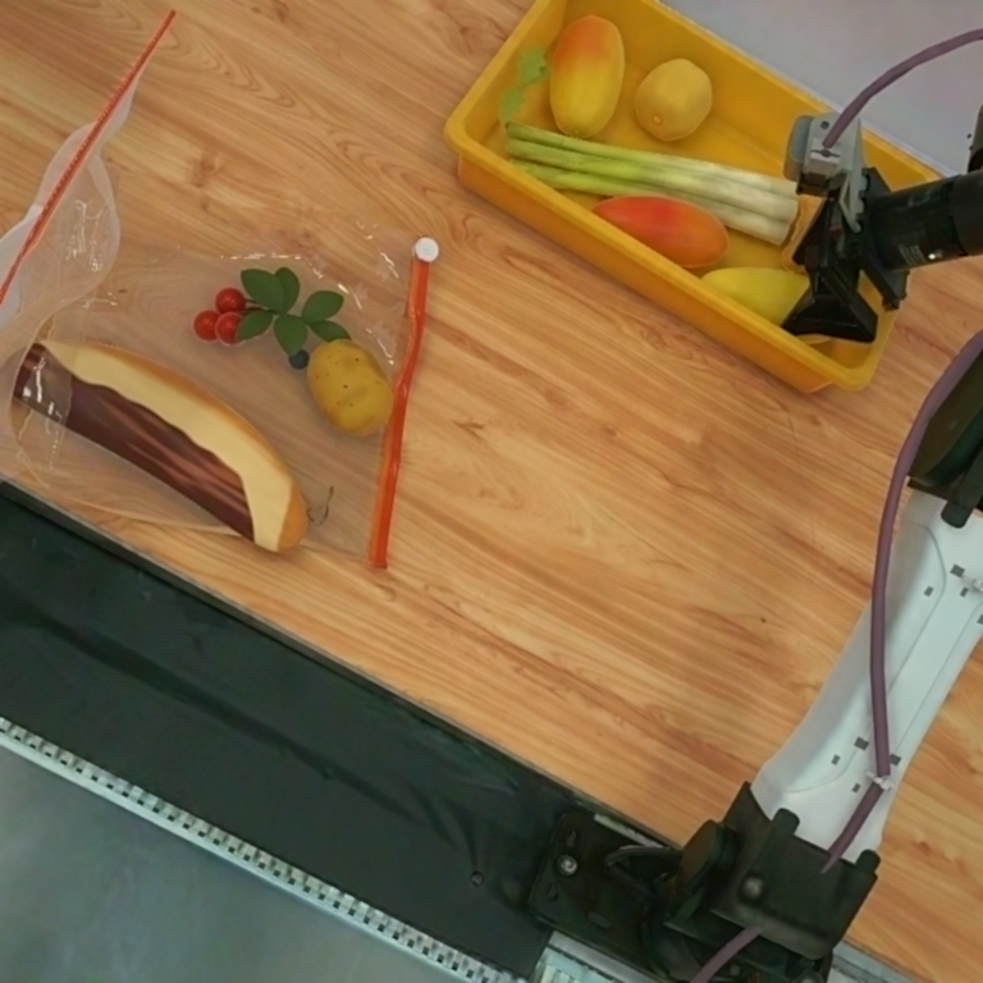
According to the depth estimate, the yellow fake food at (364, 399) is 785 mm from the camera.
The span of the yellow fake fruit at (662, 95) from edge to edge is 61 mm.
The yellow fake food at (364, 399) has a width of 51 mm.
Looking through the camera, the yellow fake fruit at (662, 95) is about 972 mm away.
